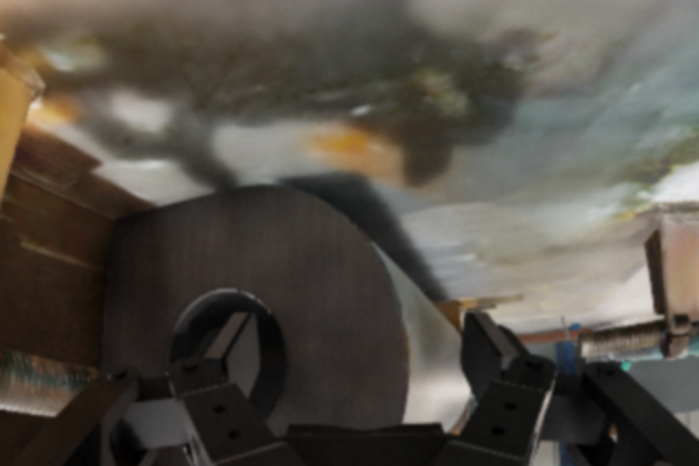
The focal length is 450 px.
[request] how should u move the fingers to reach the point at [305, 227] (side, height, depth)
Answer in cm.
[reply] left by 2.0, then up by 3.4, then forward by 2.4
[request] Tell me whether the point at [154, 254] is left or right of the end effector.
[reply] left
[request] Figure out the three-component gripper-frame offset to the point at [305, 285]. Answer in cm.
[reply] left by 1.9, then up by 1.5, then forward by 1.2
